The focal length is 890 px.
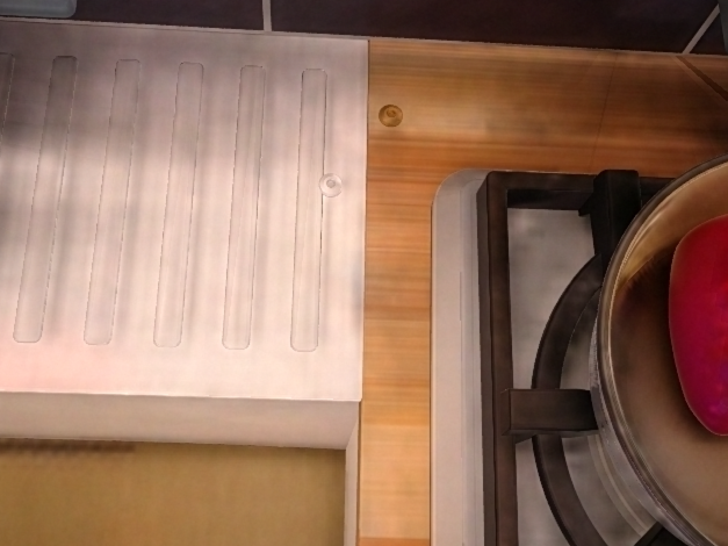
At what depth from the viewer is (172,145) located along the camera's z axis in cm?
26.0

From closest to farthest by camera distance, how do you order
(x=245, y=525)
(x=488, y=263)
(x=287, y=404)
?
(x=488, y=263) < (x=287, y=404) < (x=245, y=525)

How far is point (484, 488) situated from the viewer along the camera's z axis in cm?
22.1

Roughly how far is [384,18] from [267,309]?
0.095 metres

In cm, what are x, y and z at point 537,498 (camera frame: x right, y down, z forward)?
(4.3, 5.7, 22.3)

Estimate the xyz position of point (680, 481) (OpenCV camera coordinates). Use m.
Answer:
(0.073, 0.048, 0.205)

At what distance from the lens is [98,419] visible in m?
0.284

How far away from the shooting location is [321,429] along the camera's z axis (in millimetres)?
295

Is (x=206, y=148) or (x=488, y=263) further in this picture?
(x=206, y=148)

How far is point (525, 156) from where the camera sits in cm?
26.7

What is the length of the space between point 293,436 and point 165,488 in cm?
5.3

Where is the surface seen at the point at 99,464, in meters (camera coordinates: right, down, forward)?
(-0.096, 0.069, 0.323)

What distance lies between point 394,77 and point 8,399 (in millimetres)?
147

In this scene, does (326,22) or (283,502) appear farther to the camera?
(283,502)

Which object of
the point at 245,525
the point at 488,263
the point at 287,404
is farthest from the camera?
the point at 245,525

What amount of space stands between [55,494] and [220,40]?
170 millimetres

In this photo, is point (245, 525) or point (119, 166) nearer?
point (119, 166)

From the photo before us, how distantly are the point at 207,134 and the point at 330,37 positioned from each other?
5.0cm

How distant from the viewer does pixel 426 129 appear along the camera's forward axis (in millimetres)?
268

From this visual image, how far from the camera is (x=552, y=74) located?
27.7 centimetres

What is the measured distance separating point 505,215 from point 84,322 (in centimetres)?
11.7

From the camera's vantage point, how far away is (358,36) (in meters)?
0.276

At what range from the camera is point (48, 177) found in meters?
0.254
